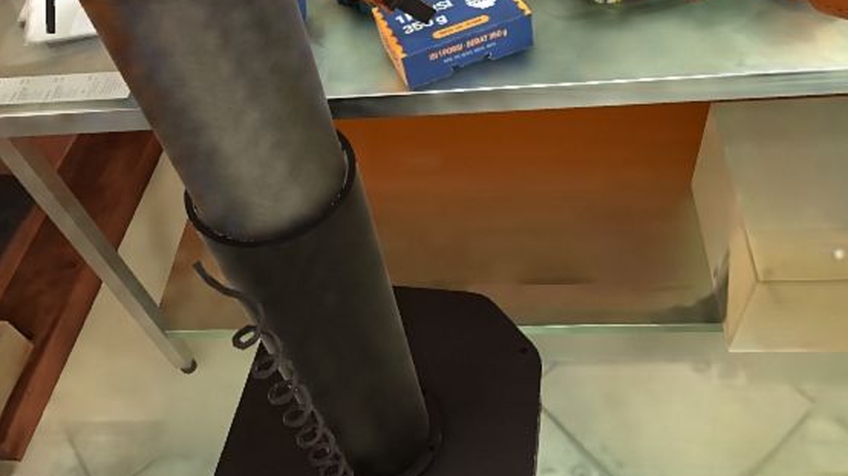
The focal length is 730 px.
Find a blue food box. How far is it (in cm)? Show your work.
Position in the image: (427, 49)
Edges: (387, 50), (523, 2)
Span in the image = sqrt((523 - 387)^2 + (50 - 2)^2) = 144 px
Physical span: about 17.8 cm
Depth = focal length * physical span / span in the image = 730 * 17.8 / 144 = 90.2 cm
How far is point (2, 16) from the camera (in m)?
1.14
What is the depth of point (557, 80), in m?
0.88
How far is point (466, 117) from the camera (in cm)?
180.5
